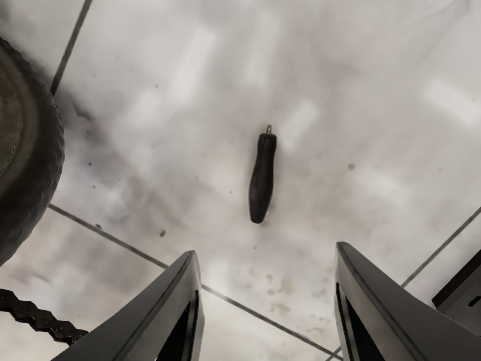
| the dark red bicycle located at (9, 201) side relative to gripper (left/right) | Left. |
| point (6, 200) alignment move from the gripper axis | 135 mm to the left; 14 mm down. |
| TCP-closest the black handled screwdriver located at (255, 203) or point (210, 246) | The black handled screwdriver. |
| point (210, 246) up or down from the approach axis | Down. |
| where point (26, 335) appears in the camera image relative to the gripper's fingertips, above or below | Below. |
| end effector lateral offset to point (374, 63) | 98 mm to the right. |
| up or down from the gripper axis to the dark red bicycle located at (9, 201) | Down. |
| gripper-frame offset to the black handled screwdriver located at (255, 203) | 7 mm to the left; 82 mm down; 157 mm forward. |
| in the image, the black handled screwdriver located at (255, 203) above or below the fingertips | Above. |
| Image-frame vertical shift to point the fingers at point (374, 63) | Up. |
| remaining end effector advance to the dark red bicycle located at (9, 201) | 65 mm. |
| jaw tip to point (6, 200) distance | 151 mm. |
